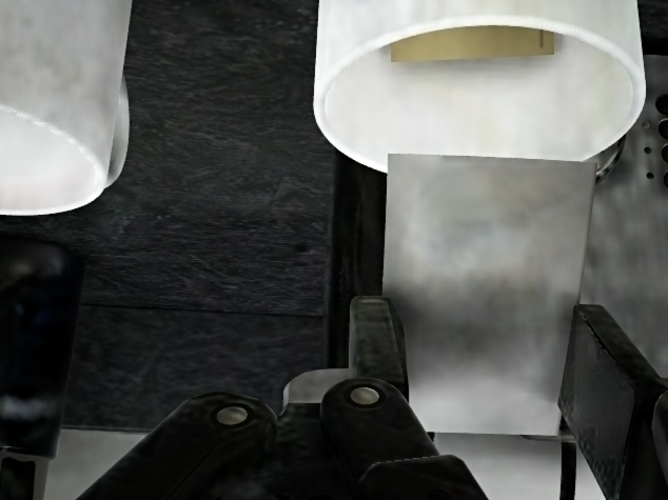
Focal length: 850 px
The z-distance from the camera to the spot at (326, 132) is 0.213 m.
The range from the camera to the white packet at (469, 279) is 0.159 m.
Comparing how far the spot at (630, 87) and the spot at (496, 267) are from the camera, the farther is the spot at (630, 87).
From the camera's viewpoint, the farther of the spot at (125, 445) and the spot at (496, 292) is the spot at (125, 445).
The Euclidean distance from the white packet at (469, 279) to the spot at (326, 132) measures 0.069 m.
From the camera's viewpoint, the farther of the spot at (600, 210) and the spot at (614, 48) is the spot at (600, 210).
